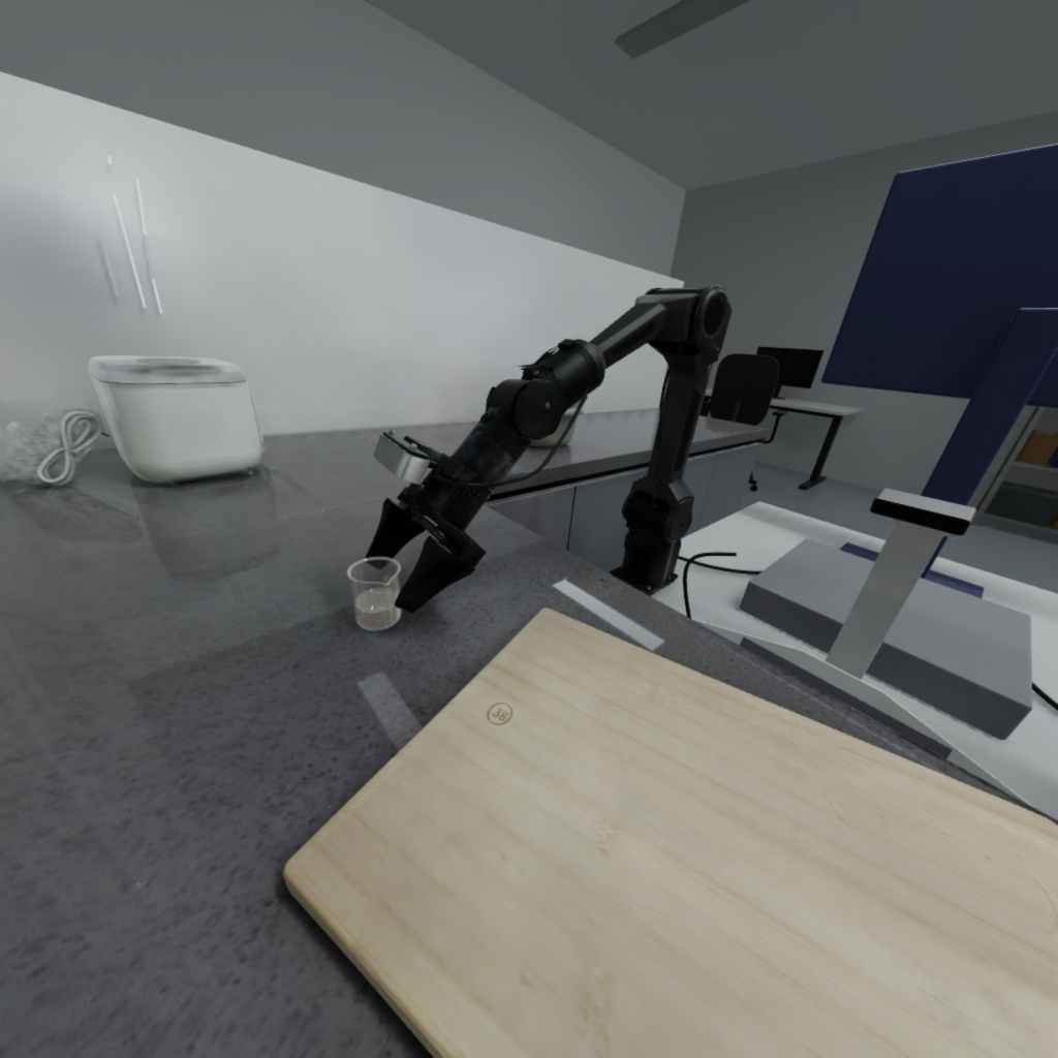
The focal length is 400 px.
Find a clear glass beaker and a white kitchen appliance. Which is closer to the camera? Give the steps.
Clear glass beaker: at (372, 588), depth ≈ 36.9 cm
White kitchen appliance: at (206, 431), depth ≈ 68.5 cm
Comparison: 36.9 < 68.5
Closer: clear glass beaker
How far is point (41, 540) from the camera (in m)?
0.500
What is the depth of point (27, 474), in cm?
63.5
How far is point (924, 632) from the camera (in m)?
0.532
